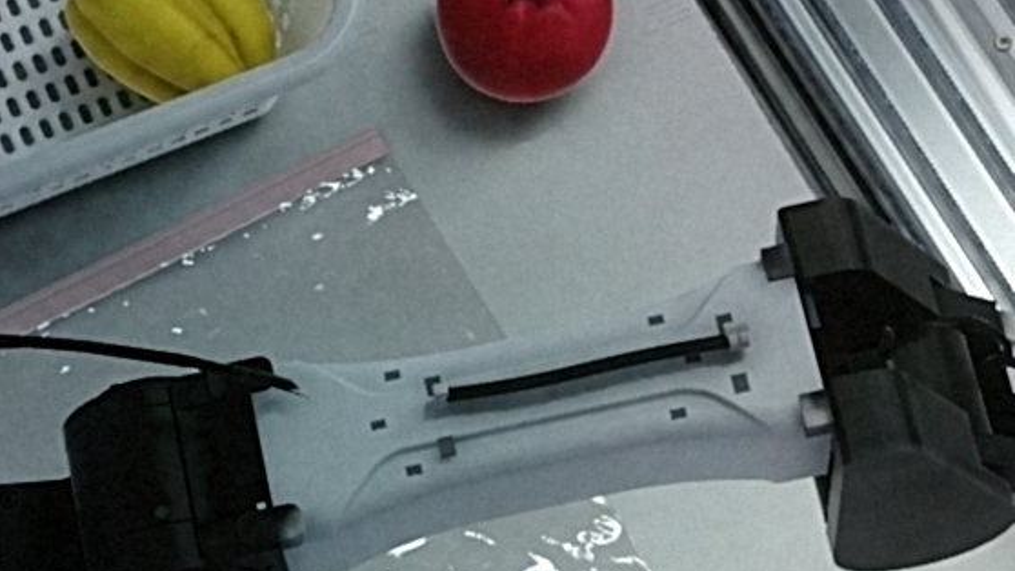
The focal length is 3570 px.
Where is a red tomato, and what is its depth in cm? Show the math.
Position in the image: (519, 26)
Opposite edges: (435, 9), (613, 9)
Size in pixels = 613 - 435 = 178 px
Actual size: about 7.8 cm
Depth = focal length * actual size / size in pixels = 3570 * 7.8 / 178 = 156.4 cm
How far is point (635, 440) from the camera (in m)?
1.131
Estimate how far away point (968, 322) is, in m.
1.141
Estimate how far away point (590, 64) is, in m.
1.576
